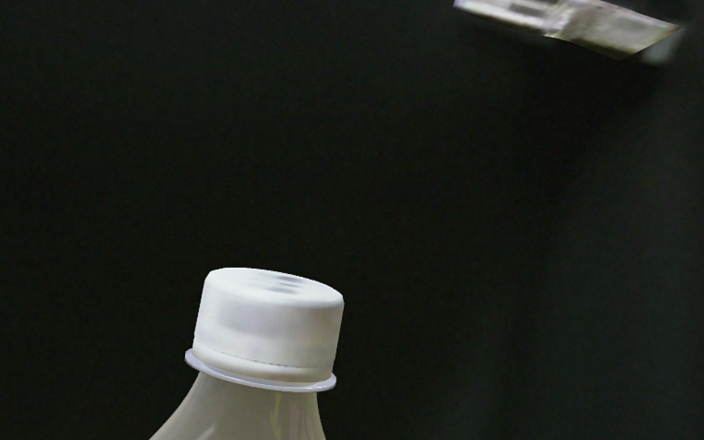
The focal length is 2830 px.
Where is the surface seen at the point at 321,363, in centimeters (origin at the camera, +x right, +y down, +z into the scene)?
(-0.7, 3.1, 60.2)

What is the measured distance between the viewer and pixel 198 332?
1.985ft

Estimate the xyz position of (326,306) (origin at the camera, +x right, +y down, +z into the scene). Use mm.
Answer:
(-5, 18, 599)

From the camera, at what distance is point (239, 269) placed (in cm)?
61.7

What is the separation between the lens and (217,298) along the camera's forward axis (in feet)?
1.967

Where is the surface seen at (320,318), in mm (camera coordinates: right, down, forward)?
(-7, 21, 599)

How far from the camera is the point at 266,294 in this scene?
0.595 meters

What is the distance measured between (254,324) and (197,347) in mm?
17

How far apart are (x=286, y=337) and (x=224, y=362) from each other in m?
0.014

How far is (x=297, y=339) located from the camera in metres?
0.596

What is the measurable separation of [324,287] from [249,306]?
0.024m

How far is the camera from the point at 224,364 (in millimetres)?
598

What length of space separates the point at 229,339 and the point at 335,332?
24 mm

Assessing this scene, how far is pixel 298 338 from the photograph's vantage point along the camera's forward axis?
0.596 meters

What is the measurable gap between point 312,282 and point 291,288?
0.038 feet

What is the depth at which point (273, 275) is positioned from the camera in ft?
2.023

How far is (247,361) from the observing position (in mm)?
596
